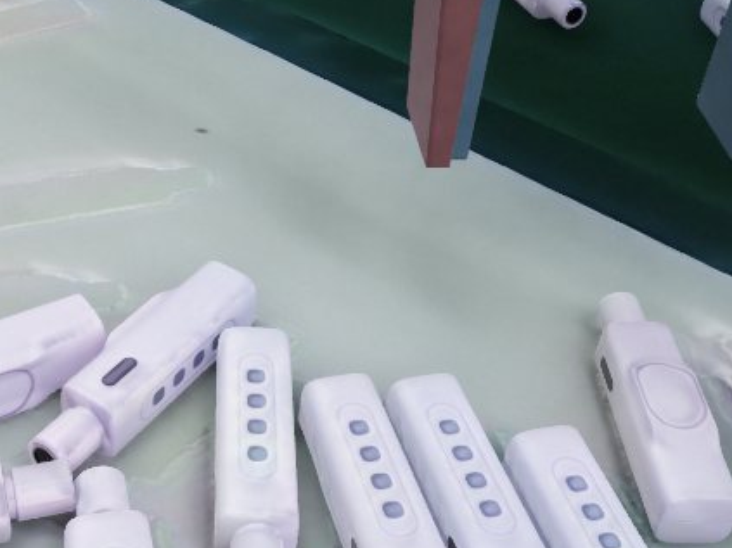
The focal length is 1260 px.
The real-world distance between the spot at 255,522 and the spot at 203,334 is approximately 4.4 cm.
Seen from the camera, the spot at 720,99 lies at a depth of 24.0 cm.
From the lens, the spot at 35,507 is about 20.6 cm away.
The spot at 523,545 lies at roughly 21.0 cm from the camera.
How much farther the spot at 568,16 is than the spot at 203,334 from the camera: 13.9 cm.
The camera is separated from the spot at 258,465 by 21.5 cm.
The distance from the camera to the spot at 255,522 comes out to 20.8 cm.
